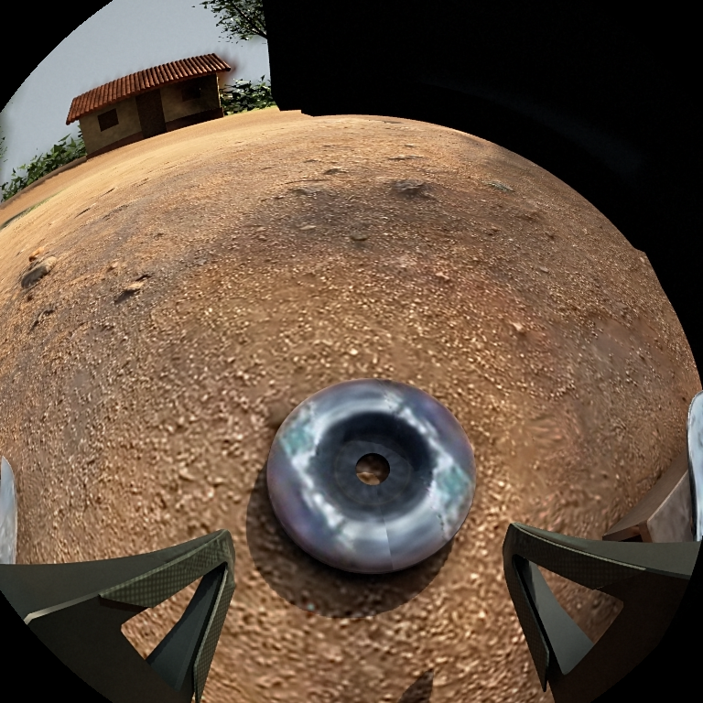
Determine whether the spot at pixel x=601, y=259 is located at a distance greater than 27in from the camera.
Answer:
No.
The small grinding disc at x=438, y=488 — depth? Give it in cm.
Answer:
Around 11.3cm.
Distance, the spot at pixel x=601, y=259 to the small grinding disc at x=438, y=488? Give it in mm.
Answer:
Around 389mm.
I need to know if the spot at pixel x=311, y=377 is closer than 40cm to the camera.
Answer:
Yes.
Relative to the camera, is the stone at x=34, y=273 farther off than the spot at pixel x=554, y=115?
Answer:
Yes.
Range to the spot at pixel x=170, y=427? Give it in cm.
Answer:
Around 14.1cm.
